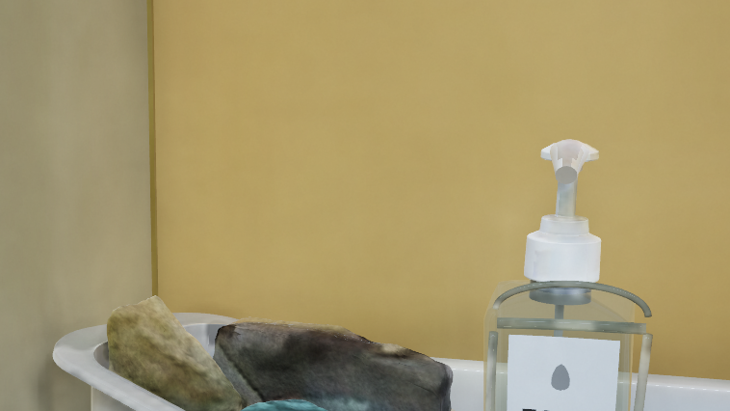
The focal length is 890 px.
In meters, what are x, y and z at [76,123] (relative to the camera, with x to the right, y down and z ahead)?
(-0.170, -0.048, 0.521)

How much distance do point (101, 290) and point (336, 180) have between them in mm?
162

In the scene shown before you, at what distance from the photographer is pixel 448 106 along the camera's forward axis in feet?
1.787

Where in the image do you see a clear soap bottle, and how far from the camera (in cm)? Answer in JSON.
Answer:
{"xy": [561, 334], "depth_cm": 39.0}

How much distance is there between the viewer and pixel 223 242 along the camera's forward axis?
594 mm

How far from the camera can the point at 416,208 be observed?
55.5 centimetres

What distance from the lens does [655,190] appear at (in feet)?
1.690

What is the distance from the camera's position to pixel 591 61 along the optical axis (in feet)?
1.704

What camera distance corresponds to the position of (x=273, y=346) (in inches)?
19.45

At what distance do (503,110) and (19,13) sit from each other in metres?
0.279

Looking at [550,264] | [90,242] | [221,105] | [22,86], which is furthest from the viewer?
[221,105]

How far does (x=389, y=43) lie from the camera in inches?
21.74

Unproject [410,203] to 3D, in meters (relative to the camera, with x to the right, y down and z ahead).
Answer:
(0.029, -0.002, 0.556)

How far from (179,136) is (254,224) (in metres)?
0.079

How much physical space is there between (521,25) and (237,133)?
0.195 m

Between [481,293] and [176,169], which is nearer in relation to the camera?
[481,293]

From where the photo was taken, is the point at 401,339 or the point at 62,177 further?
the point at 401,339

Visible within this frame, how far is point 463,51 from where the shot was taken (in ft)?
1.770
